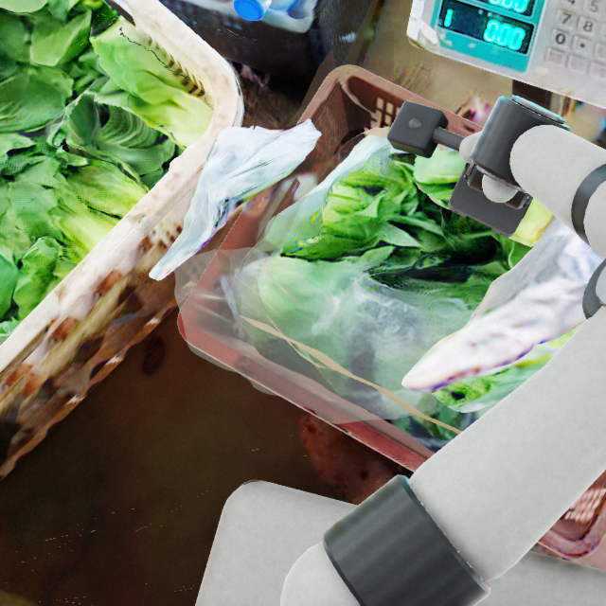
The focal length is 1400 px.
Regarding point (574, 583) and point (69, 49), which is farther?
point (69, 49)

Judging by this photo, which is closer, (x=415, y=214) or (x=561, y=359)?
(x=561, y=359)

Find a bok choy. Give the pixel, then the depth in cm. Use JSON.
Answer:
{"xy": [143, 71], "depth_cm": 144.5}

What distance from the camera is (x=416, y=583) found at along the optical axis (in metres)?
0.784

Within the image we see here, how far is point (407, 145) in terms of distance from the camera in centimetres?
125.2

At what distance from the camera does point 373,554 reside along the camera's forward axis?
2.594ft

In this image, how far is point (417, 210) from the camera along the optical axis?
143.0 centimetres

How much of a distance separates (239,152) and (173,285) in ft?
1.208

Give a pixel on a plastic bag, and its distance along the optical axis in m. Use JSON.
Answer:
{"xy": [357, 359], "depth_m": 1.299}

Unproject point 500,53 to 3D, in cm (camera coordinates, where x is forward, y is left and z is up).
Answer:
(134.6, -19.1, 24.1)

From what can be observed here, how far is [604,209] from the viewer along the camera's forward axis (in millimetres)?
912

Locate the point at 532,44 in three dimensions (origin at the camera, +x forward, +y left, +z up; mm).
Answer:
(1329, -219, 246)

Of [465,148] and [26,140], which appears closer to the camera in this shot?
[465,148]

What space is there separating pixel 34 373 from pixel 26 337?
0.135 m

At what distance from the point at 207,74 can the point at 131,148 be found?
0.449ft

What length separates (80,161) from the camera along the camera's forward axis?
1.448 m

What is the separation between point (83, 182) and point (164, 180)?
0.152 metres

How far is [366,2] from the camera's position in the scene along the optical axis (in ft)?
5.619

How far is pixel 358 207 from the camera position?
1406mm
